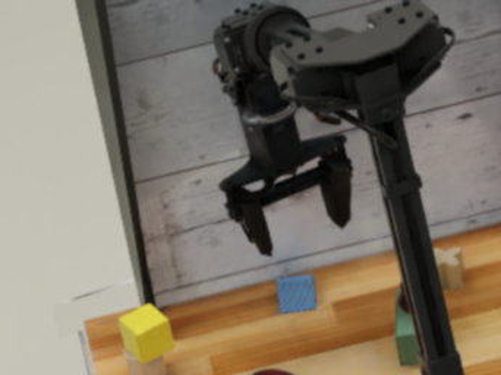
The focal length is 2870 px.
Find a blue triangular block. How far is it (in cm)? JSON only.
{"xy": [293, 289], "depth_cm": 225.7}
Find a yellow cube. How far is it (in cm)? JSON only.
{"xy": [148, 333], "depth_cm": 217.8}
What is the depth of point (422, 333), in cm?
183.7
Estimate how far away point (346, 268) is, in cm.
228.7
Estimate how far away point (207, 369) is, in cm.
221.9
